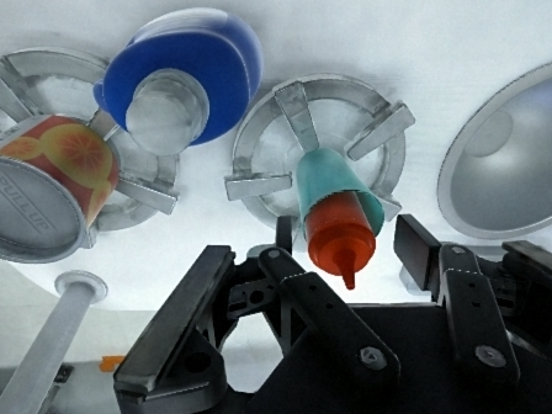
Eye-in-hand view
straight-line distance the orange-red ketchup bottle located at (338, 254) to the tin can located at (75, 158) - 14.6 centimetres
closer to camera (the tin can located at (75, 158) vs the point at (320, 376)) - the point at (320, 376)
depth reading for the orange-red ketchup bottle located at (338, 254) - 15.4 centimetres
